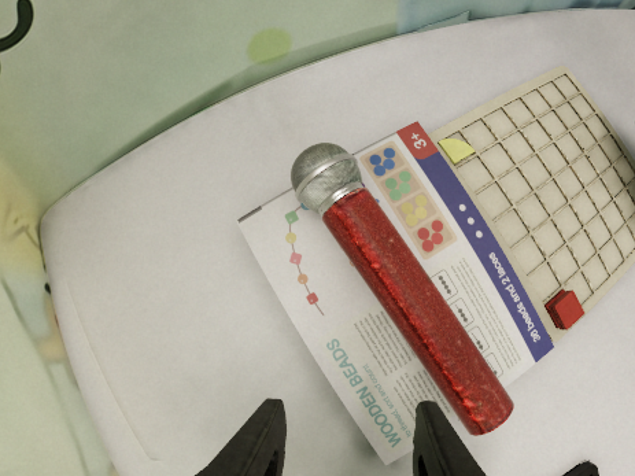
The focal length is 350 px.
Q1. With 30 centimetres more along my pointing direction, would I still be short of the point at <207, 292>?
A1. No.

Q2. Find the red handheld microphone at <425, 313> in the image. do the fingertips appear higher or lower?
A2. In the image, the fingertips appear lower than the red handheld microphone at <425, 313>.

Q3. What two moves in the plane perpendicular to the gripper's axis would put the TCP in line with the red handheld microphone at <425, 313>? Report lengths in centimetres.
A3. Shift 4.2 centimetres right and 4.1 centimetres down.

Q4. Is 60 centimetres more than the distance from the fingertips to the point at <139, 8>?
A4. Yes.

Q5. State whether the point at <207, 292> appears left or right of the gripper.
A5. Easy: left.

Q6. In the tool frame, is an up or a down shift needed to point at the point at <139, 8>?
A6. Go up.

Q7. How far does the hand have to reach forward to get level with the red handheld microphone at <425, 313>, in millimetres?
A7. I'd say 104 millimetres.

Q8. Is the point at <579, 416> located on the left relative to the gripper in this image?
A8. No.

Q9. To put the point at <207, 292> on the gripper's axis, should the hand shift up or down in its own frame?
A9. Move down.

